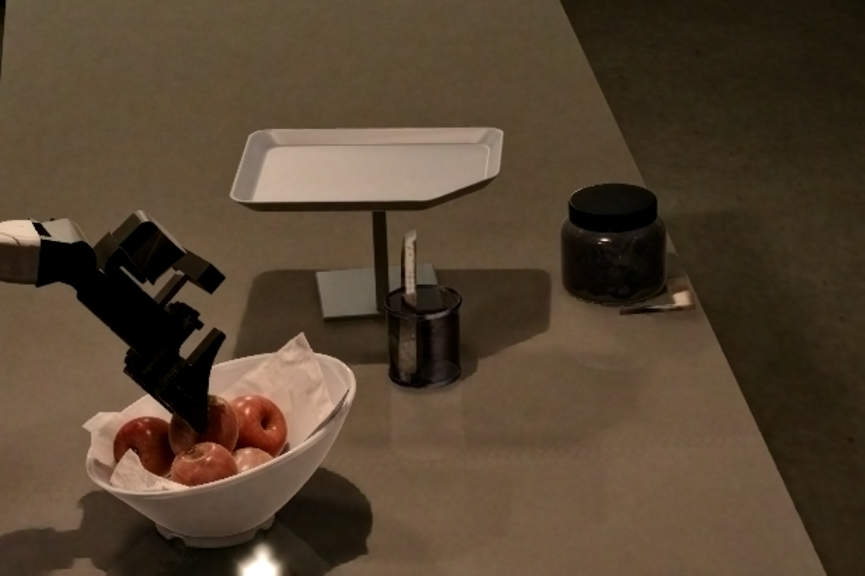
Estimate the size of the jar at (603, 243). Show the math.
True size: about 14.1 cm
Endpoints: (559, 243), (667, 243)
Apparent size = 667 - 559 = 108 px
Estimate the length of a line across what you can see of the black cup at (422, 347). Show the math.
True size: about 13.8 cm
Endpoints: (422, 284), (422, 389)
Apparent size = 389 - 284 = 105 px
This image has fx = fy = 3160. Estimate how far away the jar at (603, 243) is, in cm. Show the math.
Depth = focal length * true size / apparent size = 3160 * 14.1 / 108 = 412.6 cm
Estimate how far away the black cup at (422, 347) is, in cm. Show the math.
Depth = focal length * true size / apparent size = 3160 * 13.8 / 105 = 415.3 cm
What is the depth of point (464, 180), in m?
3.937
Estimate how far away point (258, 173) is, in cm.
398.9
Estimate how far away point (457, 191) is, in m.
3.864
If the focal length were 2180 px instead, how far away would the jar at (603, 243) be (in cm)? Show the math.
Depth = focal length * true size / apparent size = 2180 * 14.1 / 108 = 284.6 cm
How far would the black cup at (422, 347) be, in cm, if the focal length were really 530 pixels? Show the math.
Depth = focal length * true size / apparent size = 530 * 13.8 / 105 = 69.7 cm
